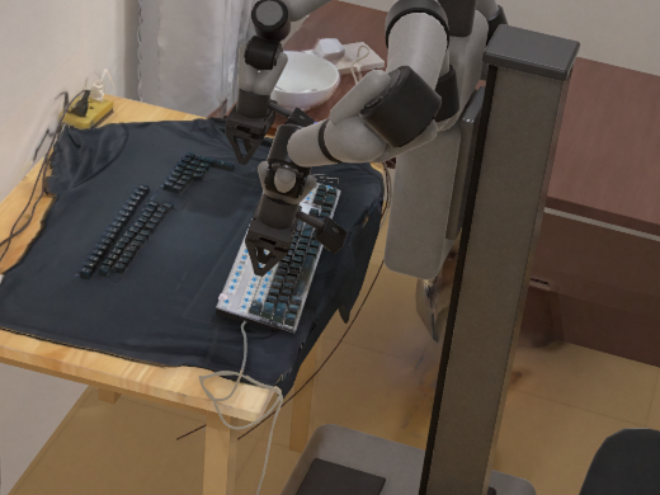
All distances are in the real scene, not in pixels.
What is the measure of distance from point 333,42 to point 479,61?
34.17 inches

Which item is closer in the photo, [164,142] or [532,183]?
[532,183]

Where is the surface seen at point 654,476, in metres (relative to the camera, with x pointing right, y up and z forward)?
(0.561, -0.396, 2.508)

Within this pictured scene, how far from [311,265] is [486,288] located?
0.30 metres

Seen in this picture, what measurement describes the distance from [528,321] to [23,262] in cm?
154.1

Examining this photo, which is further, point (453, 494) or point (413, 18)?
point (453, 494)

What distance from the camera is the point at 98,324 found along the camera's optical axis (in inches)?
90.96

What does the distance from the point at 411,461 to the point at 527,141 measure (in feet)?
3.07

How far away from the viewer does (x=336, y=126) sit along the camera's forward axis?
186.5 centimetres

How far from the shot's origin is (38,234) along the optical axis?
249.5cm

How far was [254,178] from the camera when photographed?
269.8 cm

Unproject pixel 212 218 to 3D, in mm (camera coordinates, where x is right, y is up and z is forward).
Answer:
(-206, 50, 2578)

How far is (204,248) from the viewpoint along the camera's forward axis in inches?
98.57

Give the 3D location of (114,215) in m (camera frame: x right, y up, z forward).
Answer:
(-0.374, 0.056, 2.562)

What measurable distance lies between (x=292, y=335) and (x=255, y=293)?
0.329 feet

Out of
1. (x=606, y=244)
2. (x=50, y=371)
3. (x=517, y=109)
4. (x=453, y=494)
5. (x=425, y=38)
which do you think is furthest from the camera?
(x=606, y=244)

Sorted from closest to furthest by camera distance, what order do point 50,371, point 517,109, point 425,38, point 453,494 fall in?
point 425,38
point 517,109
point 50,371
point 453,494

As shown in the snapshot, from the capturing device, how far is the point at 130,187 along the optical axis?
2.64 m

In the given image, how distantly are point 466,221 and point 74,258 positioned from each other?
2.160 ft

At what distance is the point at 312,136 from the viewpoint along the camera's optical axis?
1945 millimetres

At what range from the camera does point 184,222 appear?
256.1 cm

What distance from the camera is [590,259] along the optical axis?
3.65 metres

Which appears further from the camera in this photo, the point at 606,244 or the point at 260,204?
the point at 606,244
